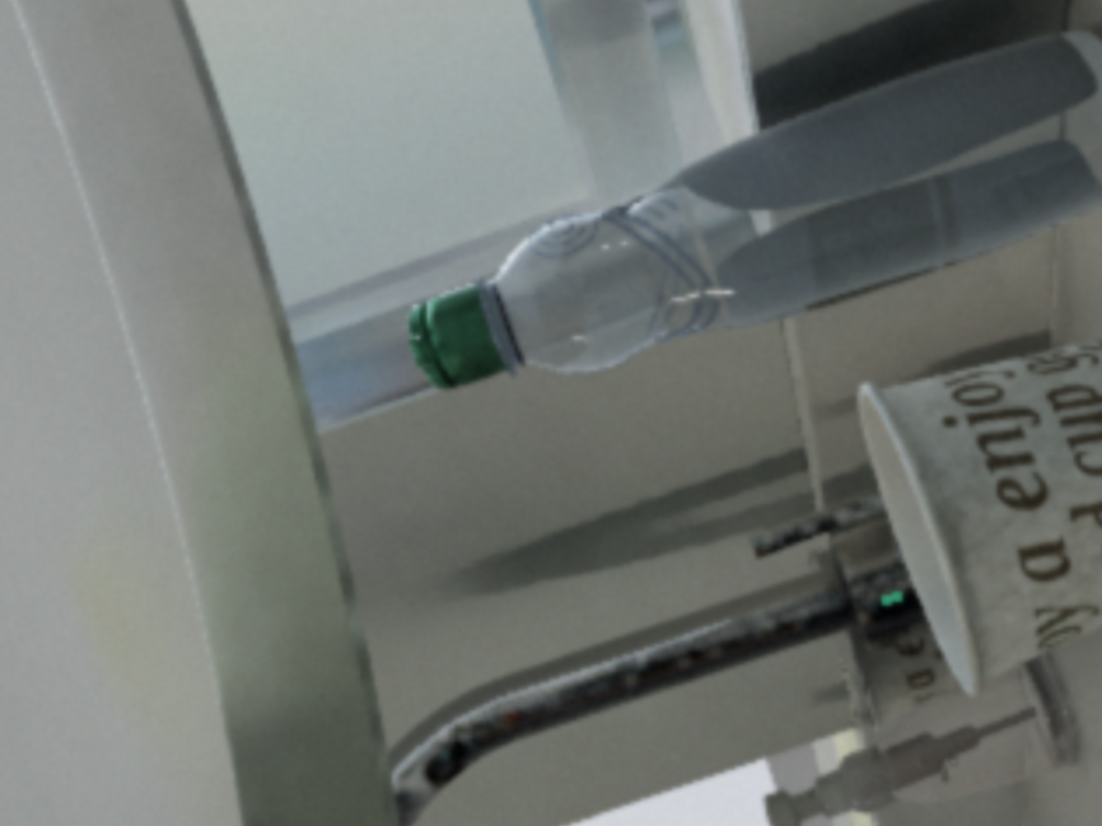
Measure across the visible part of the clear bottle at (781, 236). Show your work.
True size ≈ 5.8 cm
Edges: (748, 136), (806, 311)
Apparent size = √((806 − 748)² + (311 − 136)²) = 184 px
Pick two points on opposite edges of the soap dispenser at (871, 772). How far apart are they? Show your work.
True size ≈ 17.2 cm
Edges: (766, 809), (1066, 706)
Apparent size = √((1066 − 766)² + (809 − 706)²) = 317 px
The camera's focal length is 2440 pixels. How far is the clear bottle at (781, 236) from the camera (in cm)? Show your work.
Depth = focal length × true size / apparent size = 2440 × 5.8 / 184 = 76.9 cm
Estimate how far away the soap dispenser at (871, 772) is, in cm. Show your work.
Depth = focal length × true size / apparent size = 2440 × 17.2 / 317 = 132.4 cm
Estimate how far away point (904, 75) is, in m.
0.780
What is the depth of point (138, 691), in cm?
13.3
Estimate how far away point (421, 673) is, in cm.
120.1
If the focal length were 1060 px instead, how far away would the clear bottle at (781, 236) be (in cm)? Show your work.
Depth = focal length × true size / apparent size = 1060 × 5.8 / 184 = 33.4 cm
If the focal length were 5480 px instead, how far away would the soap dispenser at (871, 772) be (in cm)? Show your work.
Depth = focal length × true size / apparent size = 5480 × 17.2 / 317 = 297.3 cm
